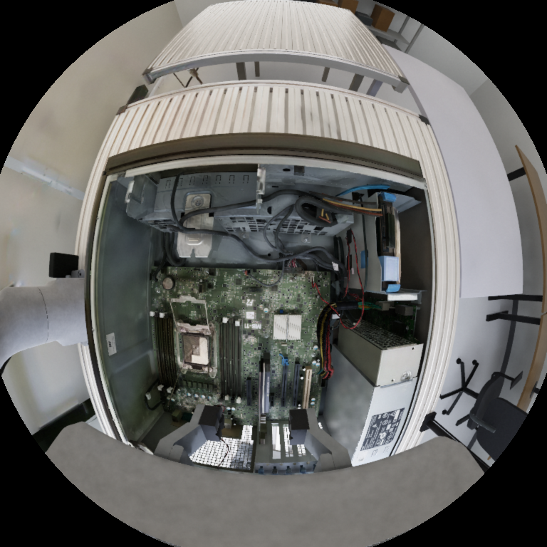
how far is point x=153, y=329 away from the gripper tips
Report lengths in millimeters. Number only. 302
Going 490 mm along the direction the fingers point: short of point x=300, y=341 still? No.
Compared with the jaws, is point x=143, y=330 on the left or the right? left
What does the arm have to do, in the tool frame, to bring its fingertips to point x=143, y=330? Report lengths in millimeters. left by 219, down by 56 and forward by 184
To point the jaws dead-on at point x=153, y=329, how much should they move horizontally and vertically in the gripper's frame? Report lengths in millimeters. left by 211 and down by 62
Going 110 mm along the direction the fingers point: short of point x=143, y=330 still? Yes.
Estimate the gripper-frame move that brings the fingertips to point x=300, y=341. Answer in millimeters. right by 55, down by 73 and forward by 208
